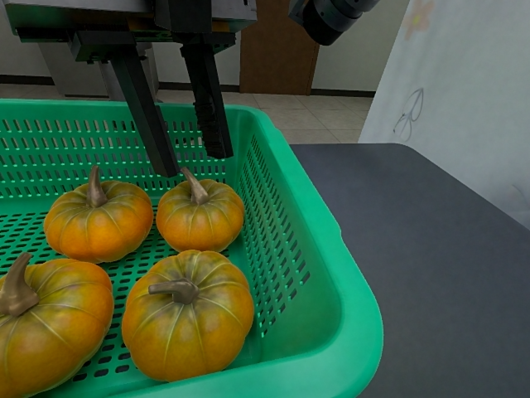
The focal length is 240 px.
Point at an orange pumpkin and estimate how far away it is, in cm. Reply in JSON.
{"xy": [204, 228], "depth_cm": 19.1}
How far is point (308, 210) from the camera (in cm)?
13.6
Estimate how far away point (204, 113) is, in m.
0.188
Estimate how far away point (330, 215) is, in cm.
13.4
